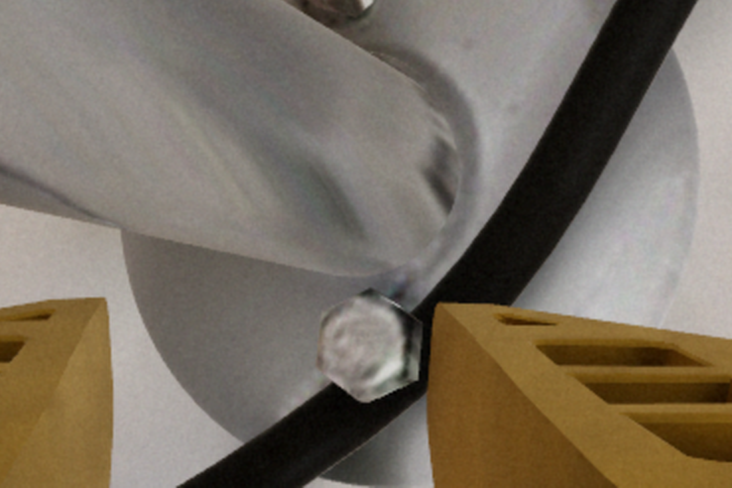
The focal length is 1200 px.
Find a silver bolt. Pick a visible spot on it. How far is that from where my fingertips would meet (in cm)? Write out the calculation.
Where the fingertips would meet: pixel (270, 369), depth ≈ 11.9 cm
Silver bolt: pixel (369, 356), depth ≈ 12.4 cm
Ahead = object depth - fingertip depth = 12.4 - 11.9 = 0.5 cm
Right of the fingertips ≈ 1.0 cm
Down from the fingertips ≈ -0.1 cm
Total distance = sqrt(ahead^2 + right^2 + down^2) = sqrt(0.5^2 + 1.0^2 + (-0.1)^2) = 1.1 cm
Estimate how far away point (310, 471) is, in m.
0.135
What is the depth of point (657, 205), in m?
0.132
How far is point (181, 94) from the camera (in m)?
0.089
